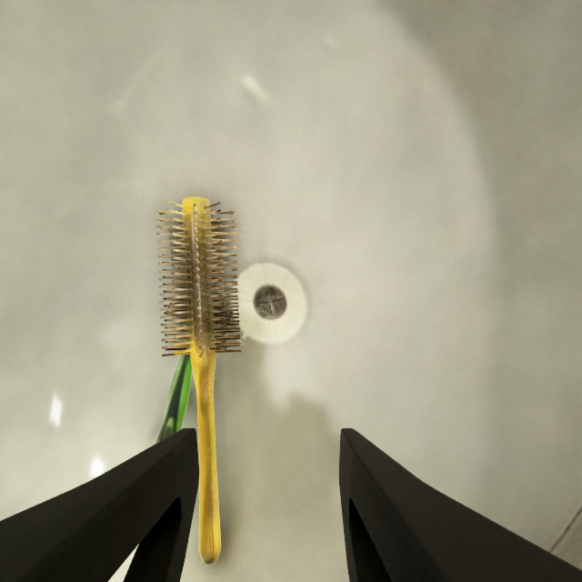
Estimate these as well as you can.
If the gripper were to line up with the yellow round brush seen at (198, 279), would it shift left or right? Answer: left
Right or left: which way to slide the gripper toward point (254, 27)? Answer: left
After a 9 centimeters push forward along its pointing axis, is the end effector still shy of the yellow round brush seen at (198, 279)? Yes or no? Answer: yes
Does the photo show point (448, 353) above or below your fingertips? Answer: above
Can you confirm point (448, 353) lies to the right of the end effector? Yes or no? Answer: yes
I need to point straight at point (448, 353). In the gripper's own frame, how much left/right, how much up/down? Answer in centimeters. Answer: right by 7.4 centimeters, then down by 1.3 centimeters
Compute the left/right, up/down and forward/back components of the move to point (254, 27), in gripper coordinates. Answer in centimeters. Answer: left by 1.2 centimeters, then up by 12.7 centimeters, then forward by 13.2 centimeters
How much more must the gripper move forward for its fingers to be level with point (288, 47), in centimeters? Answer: ~13.2 centimeters
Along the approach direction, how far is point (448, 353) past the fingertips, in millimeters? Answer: ~82 millimeters
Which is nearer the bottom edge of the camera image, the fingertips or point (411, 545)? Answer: point (411, 545)
